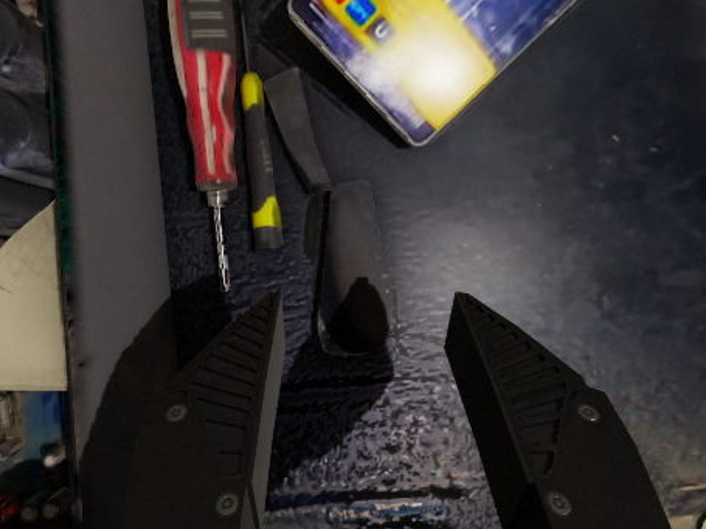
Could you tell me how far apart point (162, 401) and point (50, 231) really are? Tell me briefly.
Taking depth into account, point (162, 401) and point (50, 231) are 4 inches apart.
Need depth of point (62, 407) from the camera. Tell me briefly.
The range from the camera to point (62, 407) is 7 inches.
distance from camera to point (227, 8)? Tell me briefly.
In camera coordinates, point (227, 8) has a depth of 8 inches.
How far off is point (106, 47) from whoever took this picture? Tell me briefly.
From the viewpoint of this photo, point (106, 47) is 7 inches away.
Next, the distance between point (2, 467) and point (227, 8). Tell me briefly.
Between point (2, 467) and point (227, 8), the distance is 9 inches.
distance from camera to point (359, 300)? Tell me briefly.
The z-distance from the camera to point (359, 300) is 9 inches.
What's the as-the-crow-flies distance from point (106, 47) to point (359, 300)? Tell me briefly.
Measured in 3D, the distance from point (106, 47) to point (359, 300) is 6 inches.
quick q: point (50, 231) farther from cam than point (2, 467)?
No
